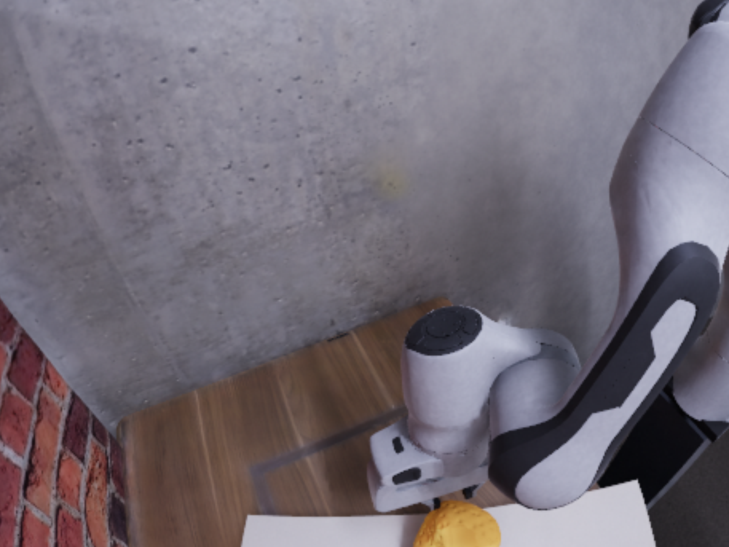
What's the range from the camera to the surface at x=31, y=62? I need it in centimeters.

That's 45.6 centimeters.

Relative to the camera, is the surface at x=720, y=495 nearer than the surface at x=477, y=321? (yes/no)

No.

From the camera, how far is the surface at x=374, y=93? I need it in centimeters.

67.4 centimeters.

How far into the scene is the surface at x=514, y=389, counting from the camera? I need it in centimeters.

36.6 centimeters, roughly.

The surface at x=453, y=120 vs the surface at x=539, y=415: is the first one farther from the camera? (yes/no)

Yes.

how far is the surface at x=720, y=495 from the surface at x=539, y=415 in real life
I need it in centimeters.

Roughly 162.2 centimeters.

